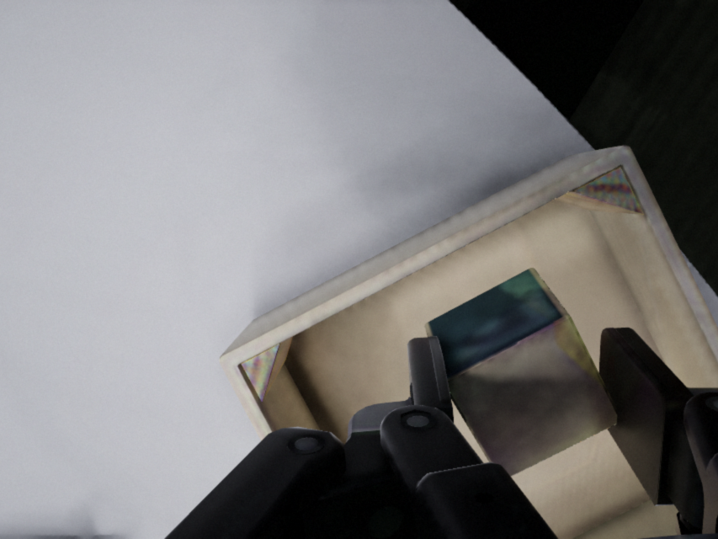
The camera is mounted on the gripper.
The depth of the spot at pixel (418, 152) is 10.6 inches.
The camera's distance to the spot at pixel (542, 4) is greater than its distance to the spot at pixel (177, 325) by 23.8 inches.
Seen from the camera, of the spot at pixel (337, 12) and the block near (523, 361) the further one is the spot at pixel (337, 12).
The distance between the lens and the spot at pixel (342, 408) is 10.8 inches.
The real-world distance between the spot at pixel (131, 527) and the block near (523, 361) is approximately 7.8 inches.
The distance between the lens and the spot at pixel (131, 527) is 11.3 inches.
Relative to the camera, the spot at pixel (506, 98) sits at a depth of 10.5 inches.
